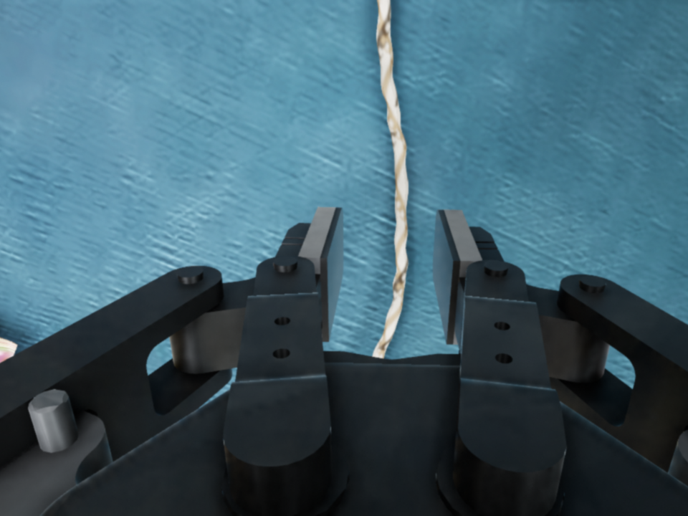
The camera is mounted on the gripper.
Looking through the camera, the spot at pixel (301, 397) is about 7 centimeters away.
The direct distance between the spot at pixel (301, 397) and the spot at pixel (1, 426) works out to 4 centimeters.
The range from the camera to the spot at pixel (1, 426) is 8 centimeters.
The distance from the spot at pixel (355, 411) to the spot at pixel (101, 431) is 4 centimeters.
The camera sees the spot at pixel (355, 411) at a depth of 8 centimeters.
